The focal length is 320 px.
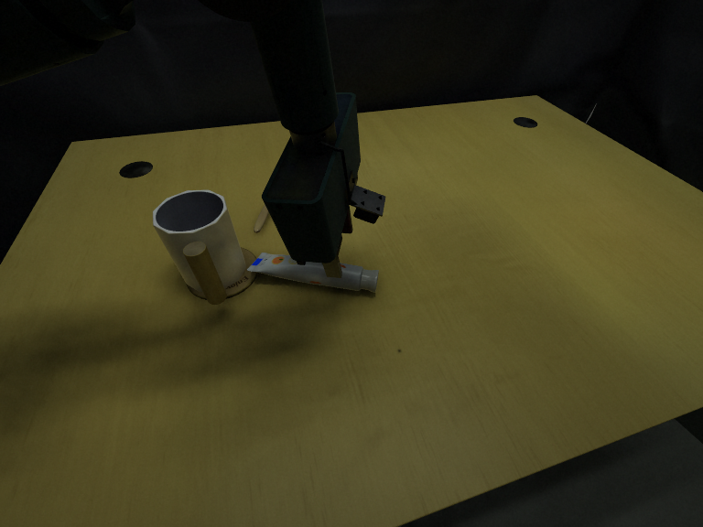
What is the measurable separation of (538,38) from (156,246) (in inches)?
44.05

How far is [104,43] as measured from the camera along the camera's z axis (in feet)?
2.188

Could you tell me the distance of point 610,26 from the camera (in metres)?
0.874

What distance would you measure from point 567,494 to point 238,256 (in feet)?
3.688

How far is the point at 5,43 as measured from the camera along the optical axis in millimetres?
153

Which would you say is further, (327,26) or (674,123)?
(674,123)

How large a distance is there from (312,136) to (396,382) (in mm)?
268

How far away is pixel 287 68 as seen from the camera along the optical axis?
20.4cm

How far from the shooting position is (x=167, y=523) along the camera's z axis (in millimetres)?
271

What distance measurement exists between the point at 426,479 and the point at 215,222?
1.112 ft

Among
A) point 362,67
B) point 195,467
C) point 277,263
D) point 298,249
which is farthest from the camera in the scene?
point 362,67

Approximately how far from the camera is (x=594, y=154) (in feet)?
2.344

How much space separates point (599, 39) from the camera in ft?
2.947

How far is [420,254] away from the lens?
49.1cm

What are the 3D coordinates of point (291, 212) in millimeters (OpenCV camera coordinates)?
(-44, -37, 234)

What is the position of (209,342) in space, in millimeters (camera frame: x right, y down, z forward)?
(-170, 95, 384)

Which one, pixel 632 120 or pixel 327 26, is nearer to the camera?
pixel 327 26
